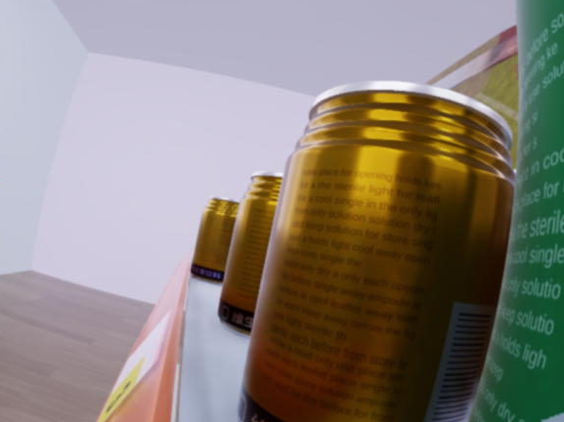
Operator: How far off is point [451, 291] from whoever took this picture? Give it in cm.
Robot: 6.7
Operator: If you stretched a string from point [416, 185] straight to point [354, 85], how long would it be? Give it in cm.
Robot: 2.9
Operator: Give me the range from the camera to point [416, 185]. Give it in cm.
Robot: 6.9
Operator: More than 10 cm between the camera and point [297, 390]? Yes or no?
Robot: No
Operator: how far apart point [290, 282] and point [415, 237]
Give it in cm.
Robot: 2.8
Operator: At what distance from the camera does point [290, 282] appear? Give it in cm.
Robot: 7.9
Operator: Give me the range from the camera to point [415, 237]. Give it in cm.
Robot: 6.8
Operator: Tell me the distance from the camera to point [354, 85]. Give it in cm.
Robot: 8.3
